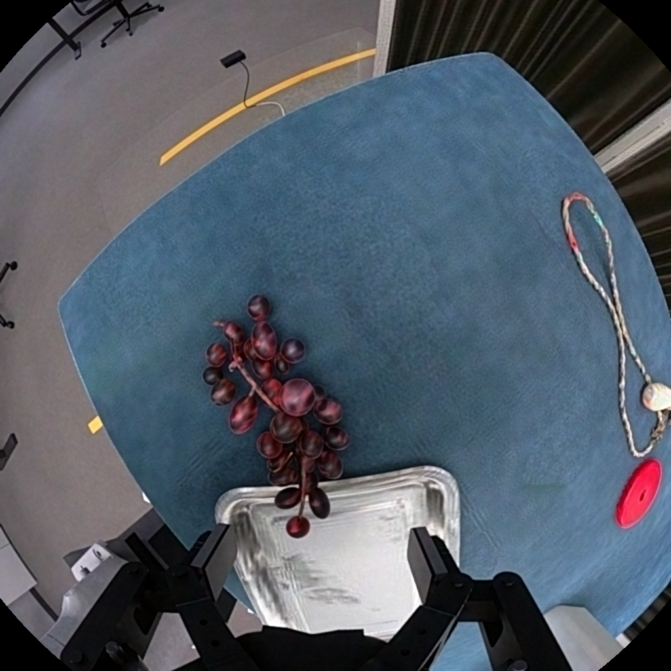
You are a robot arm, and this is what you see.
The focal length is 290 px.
Prompt: Camera distance of the cord seen at 618,330? Answer in m. Tell me briefly.
Response: 0.196 meters from the camera.

Prompt: depth of the cream toy hammer seen at 656,400
Answer in m. Tell me briefly.
Response: Approximately 0.172 meters.

Prompt: Tell me how far into the scene point 453,316 sits, measured from the camera. Answer in m. Tell me briefly.
Response: Roughly 0.207 meters from the viewpoint.

Prompt: I'm trying to tell which is farther from the camera, point 460,599 or the red disc seen at 632,482. Answer in a sentence.
Response: I'd go with the red disc seen at 632,482.

